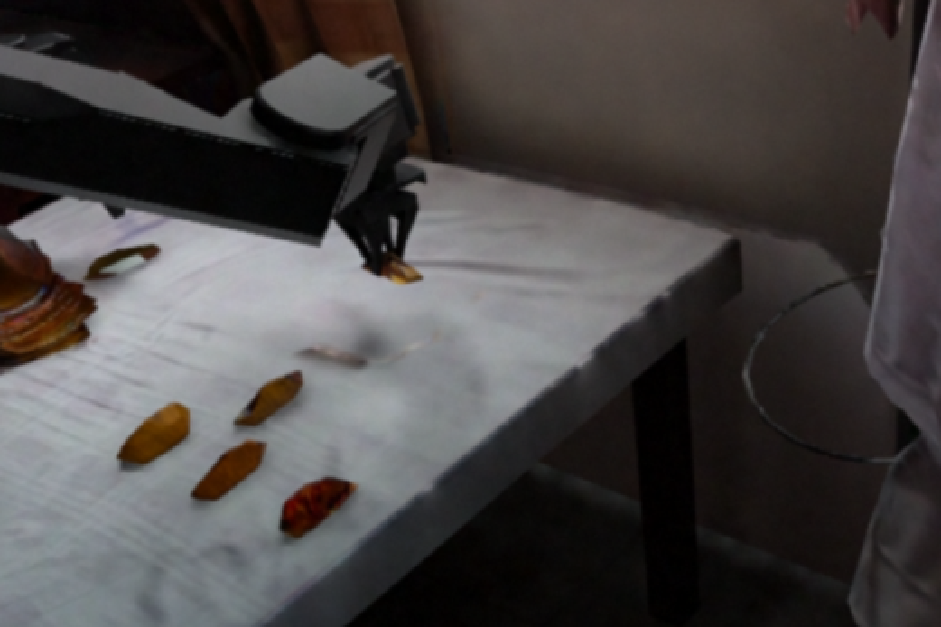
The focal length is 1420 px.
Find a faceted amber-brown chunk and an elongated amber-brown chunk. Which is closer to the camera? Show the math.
Faceted amber-brown chunk: at (176, 418), depth ≈ 137.9 cm
Elongated amber-brown chunk: at (322, 501), depth ≈ 123.6 cm
Depths: 123.6 < 137.9
Answer: elongated amber-brown chunk
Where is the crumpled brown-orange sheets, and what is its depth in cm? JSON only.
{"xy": [0, 288], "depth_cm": 166.8}
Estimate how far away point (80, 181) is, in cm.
103.0
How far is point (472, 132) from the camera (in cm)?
193.5
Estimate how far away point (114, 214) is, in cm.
166.2
